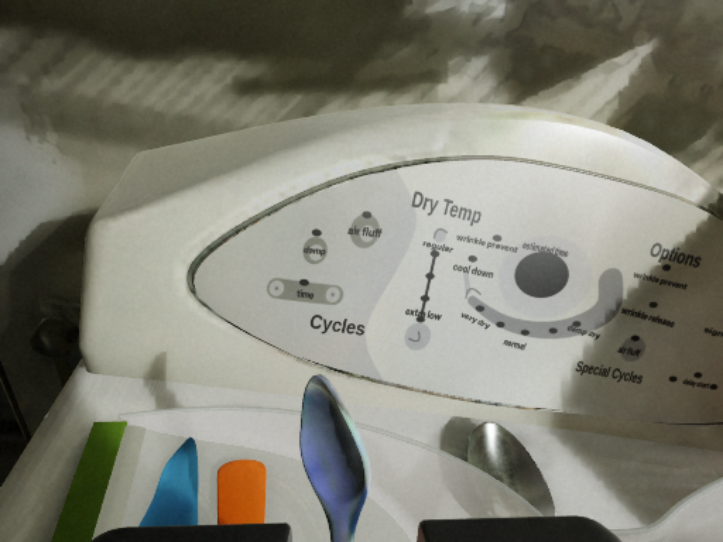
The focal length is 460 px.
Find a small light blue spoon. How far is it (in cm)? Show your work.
Pixel: (332, 472)
Endpoints: (307, 384), (358, 522)
Size in the image = √((358 - 307)² + (522 - 384)²) = 147 px
True size ≈ 4.2 cm
Depth = focal length × true size / size in the image = 460 × 4.2 / 147 = 13.1 cm
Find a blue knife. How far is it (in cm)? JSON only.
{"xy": [181, 484], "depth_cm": 20.9}
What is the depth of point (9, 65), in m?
0.456
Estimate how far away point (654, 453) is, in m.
0.286
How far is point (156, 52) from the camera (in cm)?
45.7
